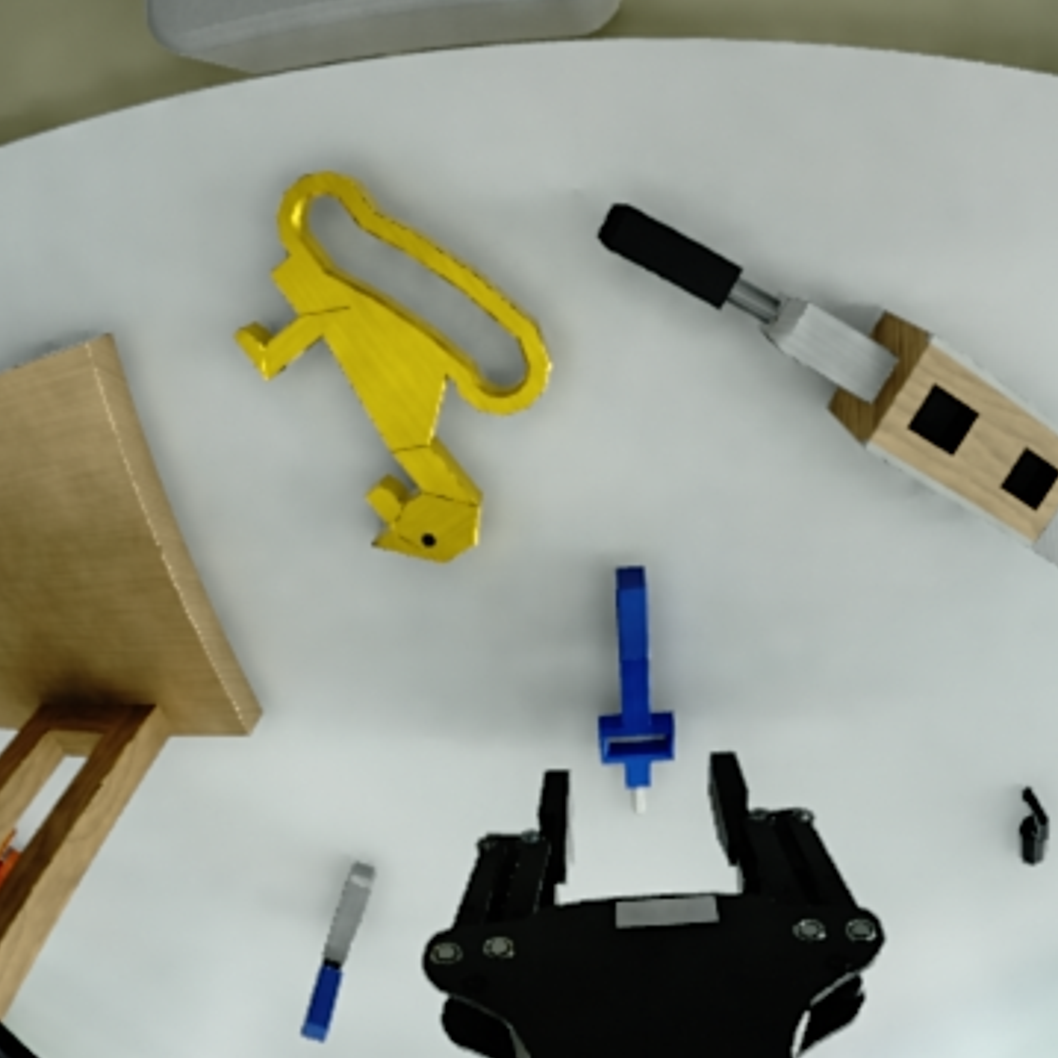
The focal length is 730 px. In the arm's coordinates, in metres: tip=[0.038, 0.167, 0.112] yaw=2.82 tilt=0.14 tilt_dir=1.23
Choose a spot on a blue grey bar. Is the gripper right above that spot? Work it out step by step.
Blue grey bar: at (337, 956)
Where the gripper would land: (636, 732)
Gap right in the picture: about -0.122 m
Gap up in the picture: about -0.114 m
Picture right, in the arm's axes = (cos(yaw), sin(yaw)) = (cos(2.82), sin(2.82)) = (-0.949, 0.316)
Picture up, in the arm's axes = (-sin(yaw), cos(yaw)) = (-0.316, -0.949)
Move = gap right * picture right + gap up * picture up = -0.122 * (-0.949, 0.316) + (-0.114) * (-0.316, -0.949) = (0.152, 0.070) m
Target = tip + move = (0.038, 0.167) + (0.152, 0.070) = (0.190, 0.237) m
Distance to move = sqrt(0.152^2 + 0.070^2) = 0.167 m
Lined up (within 0.02 m)? 0.167 >= 0.02, so no
